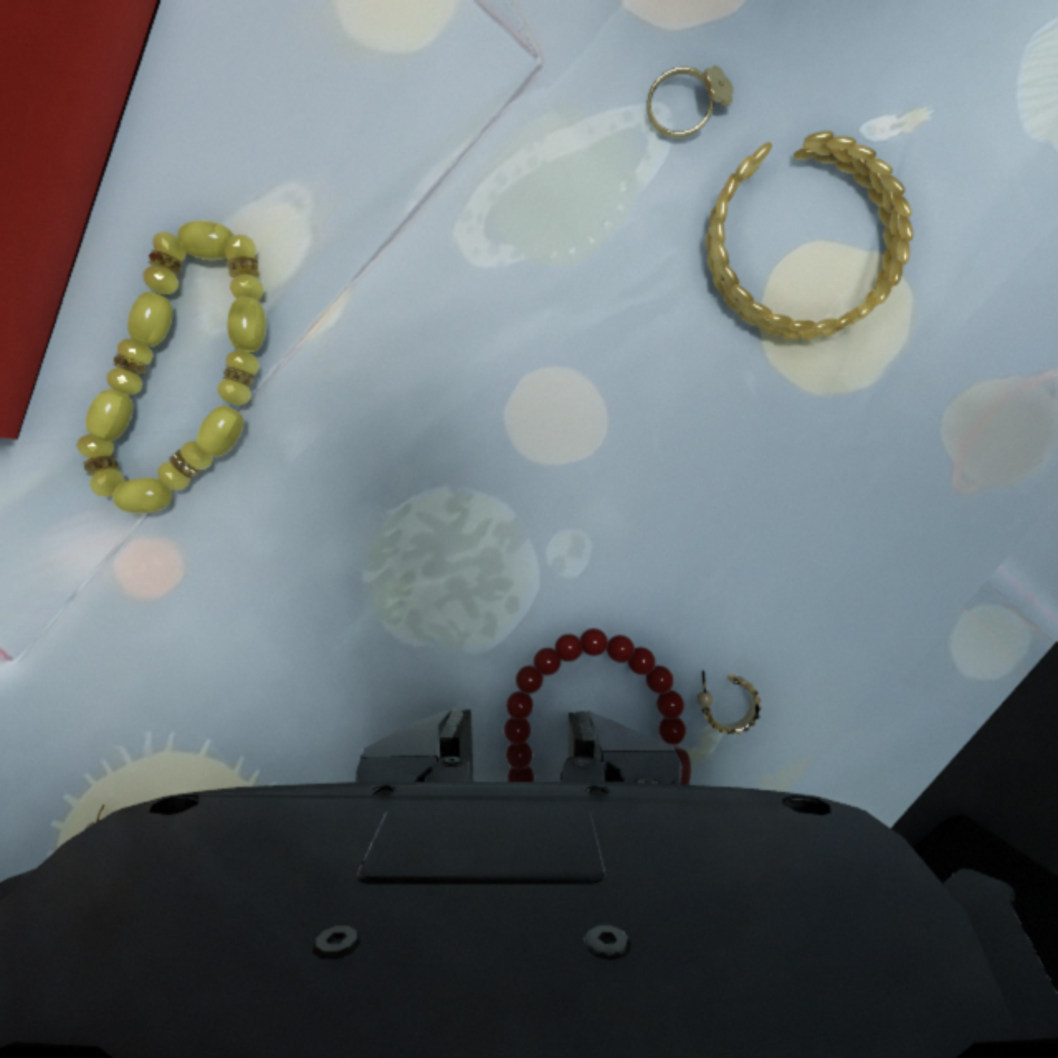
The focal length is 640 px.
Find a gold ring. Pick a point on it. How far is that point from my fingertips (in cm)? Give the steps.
Where the fingertips would meet: at (521, 762), depth ≈ 16.7 cm
Gold ring: at (718, 85), depth ≈ 18.3 cm
Forward = object depth − fingertip depth = 18.3 − 16.7 = 1.6 cm
Right of the fingertips ≈ 5.6 cm
Down from the fingertips ≈ -18.8 cm
Distance = √(forward² + right² + down²) = √(1.6² + 5.6² + (-18.8)²) = 19.7 cm
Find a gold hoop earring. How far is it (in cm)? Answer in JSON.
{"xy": [705, 696], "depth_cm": 18.7}
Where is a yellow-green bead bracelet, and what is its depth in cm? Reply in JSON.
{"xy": [134, 351], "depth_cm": 18.2}
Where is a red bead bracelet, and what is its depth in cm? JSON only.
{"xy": [518, 748], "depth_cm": 18.5}
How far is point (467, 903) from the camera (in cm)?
4.7
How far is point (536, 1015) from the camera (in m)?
0.036
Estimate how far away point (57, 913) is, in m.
0.046
